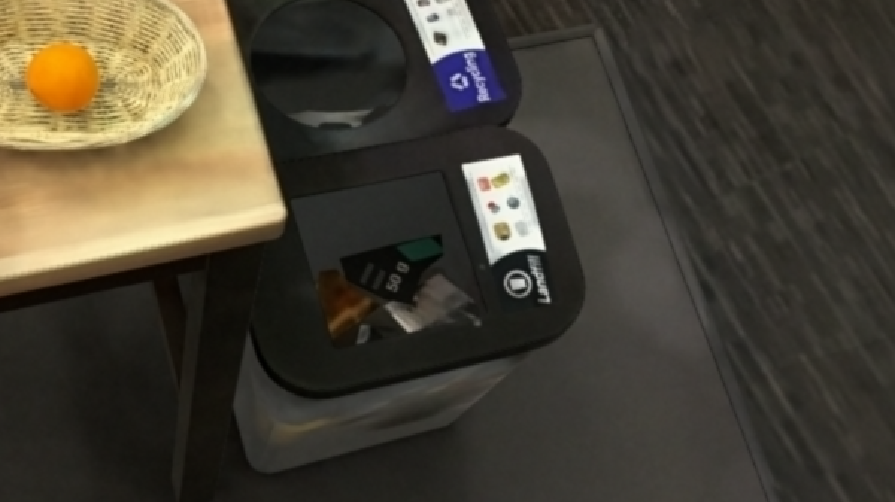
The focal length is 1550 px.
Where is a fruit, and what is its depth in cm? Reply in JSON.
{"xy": [63, 82], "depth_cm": 126.3}
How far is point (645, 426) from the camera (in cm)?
240.9
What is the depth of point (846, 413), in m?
2.519
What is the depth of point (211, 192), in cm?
131.8
